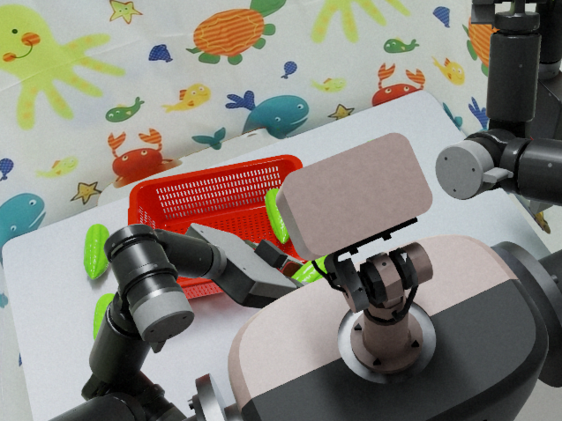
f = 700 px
- From where the camera stands, is the green bitter melon located at (91, 254) or the point at (385, 417) closer?
- The point at (385, 417).
- Say the depth of the point at (244, 297). [inches]
- 35.5 inches.
- Is it more than 90 inches from the camera to the point at (97, 243)? Yes or no?
- No.
- camera to the point at (498, 138) distance pls
[inches]
- 35.4 inches.
